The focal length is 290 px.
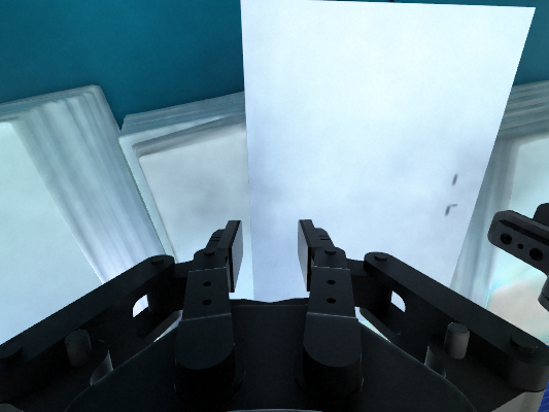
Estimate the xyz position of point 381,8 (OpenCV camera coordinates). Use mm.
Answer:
(59, -108, 159)

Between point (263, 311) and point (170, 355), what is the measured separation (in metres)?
0.026

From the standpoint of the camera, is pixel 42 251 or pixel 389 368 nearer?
pixel 389 368

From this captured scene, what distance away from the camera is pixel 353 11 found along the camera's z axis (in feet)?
0.516

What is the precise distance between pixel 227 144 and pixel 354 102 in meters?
0.082

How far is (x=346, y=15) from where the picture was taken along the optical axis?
0.158m

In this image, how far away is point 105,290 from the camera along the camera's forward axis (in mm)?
92

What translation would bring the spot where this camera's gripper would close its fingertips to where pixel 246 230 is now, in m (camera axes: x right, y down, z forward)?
(-0.017, -0.002, 0.048)

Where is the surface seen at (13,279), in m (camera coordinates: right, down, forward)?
(-0.198, 0.056, 0.223)

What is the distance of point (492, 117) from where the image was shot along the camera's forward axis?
19.6 centimetres

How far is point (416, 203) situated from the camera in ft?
0.707

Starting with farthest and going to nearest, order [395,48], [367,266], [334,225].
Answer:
[334,225] → [395,48] → [367,266]

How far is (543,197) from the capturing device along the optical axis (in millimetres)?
222

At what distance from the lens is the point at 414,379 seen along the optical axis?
0.062m

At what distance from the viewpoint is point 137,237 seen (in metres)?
0.291

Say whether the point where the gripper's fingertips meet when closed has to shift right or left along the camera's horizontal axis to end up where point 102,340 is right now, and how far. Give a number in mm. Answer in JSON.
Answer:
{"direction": "left", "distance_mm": 48}

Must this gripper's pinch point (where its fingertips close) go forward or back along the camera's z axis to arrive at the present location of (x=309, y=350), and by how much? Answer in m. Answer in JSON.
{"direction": "back", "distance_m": 0.097}

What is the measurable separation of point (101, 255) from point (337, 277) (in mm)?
223

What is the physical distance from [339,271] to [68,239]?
213 millimetres

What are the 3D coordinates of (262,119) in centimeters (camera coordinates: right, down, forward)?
(-0.7, -5.1, 17.3)

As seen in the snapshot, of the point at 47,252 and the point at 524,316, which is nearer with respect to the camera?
the point at 47,252

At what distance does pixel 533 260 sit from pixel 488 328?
0.360 ft

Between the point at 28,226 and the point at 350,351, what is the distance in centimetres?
24.2

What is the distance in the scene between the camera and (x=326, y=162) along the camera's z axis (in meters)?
0.190

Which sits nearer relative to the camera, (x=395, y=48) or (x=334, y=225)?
(x=395, y=48)

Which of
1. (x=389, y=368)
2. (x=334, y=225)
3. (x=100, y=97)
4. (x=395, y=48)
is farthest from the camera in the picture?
(x=100, y=97)

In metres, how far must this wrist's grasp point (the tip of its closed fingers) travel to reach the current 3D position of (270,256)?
0.062
